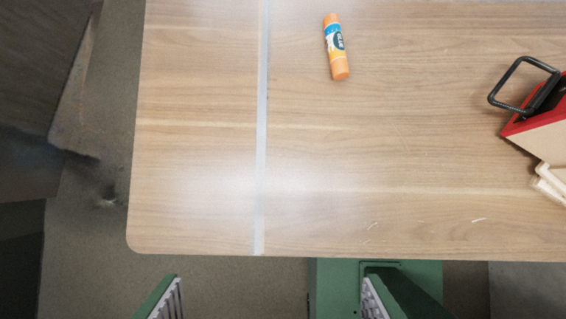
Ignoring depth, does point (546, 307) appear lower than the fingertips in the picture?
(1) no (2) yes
2

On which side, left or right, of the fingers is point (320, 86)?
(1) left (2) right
2

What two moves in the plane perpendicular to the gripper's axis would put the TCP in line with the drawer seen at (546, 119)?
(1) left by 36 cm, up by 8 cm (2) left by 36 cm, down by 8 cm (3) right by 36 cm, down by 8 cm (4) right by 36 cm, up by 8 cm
4

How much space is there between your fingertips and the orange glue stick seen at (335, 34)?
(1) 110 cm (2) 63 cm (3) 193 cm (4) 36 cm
4

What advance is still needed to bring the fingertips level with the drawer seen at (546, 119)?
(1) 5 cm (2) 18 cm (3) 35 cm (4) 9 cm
2

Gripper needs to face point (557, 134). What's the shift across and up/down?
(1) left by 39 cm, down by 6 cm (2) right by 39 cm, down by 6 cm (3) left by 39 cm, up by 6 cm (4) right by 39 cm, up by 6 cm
4

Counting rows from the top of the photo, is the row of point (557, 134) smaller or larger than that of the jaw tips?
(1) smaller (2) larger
1

